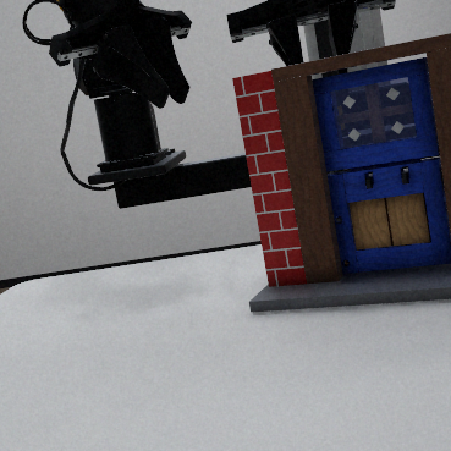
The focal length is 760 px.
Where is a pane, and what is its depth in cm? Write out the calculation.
Position in the image: (353, 115)
Edge pixels: (334, 119), (411, 107)
Size in pixels = √((411 - 334)² + (119 - 107)²) = 78 px
Physical size ≈ 5.9 cm
Depth = focal length · physical size / size in pixels = 760 · 5.9 / 78 = 57.5 cm
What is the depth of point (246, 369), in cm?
48.3
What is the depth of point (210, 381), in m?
0.473
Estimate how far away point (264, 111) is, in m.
0.608
